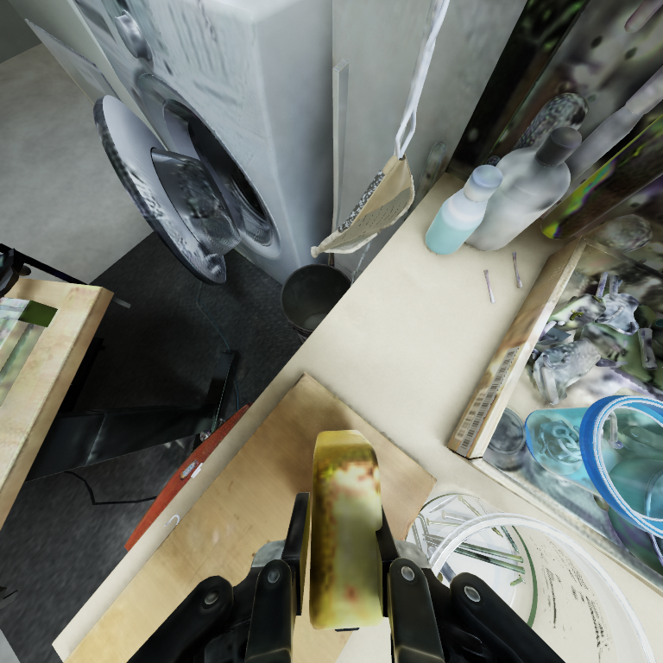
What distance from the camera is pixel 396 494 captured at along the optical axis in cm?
16.5

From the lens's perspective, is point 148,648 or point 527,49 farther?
point 527,49

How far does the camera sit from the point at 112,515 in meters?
0.94

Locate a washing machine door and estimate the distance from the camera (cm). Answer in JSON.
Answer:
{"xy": [155, 176], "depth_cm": 55.9}

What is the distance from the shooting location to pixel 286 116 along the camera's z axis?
42.5cm

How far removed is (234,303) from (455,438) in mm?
1271

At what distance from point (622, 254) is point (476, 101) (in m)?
0.23

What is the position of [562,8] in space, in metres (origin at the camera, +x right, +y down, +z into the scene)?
(0.166, -0.232, 0.152)

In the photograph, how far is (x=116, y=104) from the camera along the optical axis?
0.53 metres

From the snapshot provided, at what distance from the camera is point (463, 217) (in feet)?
0.65

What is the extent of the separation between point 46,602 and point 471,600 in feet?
5.77

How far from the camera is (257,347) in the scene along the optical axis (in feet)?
3.78

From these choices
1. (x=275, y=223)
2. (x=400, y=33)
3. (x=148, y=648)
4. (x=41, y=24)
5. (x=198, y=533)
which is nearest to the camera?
(x=148, y=648)

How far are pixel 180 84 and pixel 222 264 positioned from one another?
1.653ft

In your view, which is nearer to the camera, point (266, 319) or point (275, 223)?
point (275, 223)

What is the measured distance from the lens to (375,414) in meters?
0.20

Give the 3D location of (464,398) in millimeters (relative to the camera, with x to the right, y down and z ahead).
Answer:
(128, 64, 203)

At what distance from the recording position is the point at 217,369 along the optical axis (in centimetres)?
101.4
